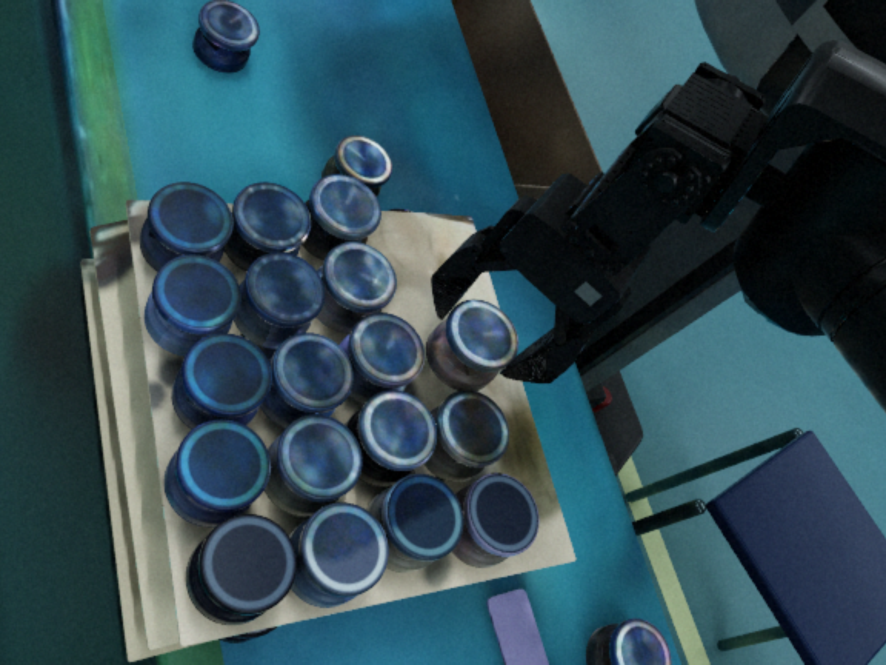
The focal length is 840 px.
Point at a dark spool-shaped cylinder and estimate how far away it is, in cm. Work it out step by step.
Pixel: (253, 567)
Endpoints: (200, 612), (282, 529)
Span in pixels = √((282 - 200)² + (612 - 529)²) = 117 px
Actual span ≈ 7.2 cm
Depth = focal length · actual span / span in pixels = 840 · 7.2 / 117 = 51.7 cm
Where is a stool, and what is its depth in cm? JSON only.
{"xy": [822, 544], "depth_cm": 123.7}
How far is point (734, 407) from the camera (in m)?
1.992
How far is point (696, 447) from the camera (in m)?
1.880
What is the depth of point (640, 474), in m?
1.774
